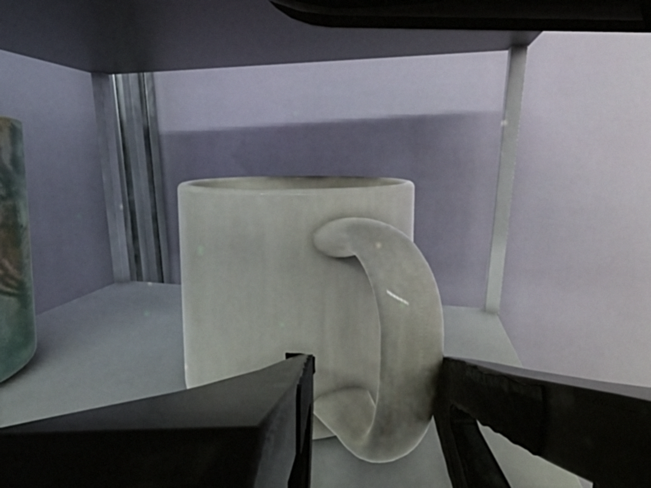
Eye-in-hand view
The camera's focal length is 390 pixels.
(1) What's the camera depth reading for the white mug @ (314,237), in cm? Format: JSON
Solution: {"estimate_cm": 11.8}
(2) Compute the depth of the point at (61,332) in camera coordinates. Measure in cm. Format: JSON
Solution: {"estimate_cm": 22.5}
(3) Depth order question: does the point at (64,374) come after the point at (327,44) going away from the camera? Format: JSON
Solution: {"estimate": false}
(4) How do the point at (468,471) and the point at (365,81) compare, which is closer to the camera? Format: JSON
Solution: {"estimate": "point at (468,471)"}
(5) Find the real distance, not the image one, between the white mug @ (314,237) and the point at (54,321). Measure in cm. Format: JSON
Solution: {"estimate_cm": 21.0}
(6) Report the depth value at the point at (54,321). Measure in cm. Format: JSON
Solution: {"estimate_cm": 24.1}
(7) Tell me the distance from the viewpoint to the point at (188,64). Measure in cm. Format: JSON
Solution: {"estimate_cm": 25.9}
(8) Estimate the distance that separates the point at (468,471) and the point at (64,374). Measure in cm. Format: JSON
Solution: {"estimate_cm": 18.2}
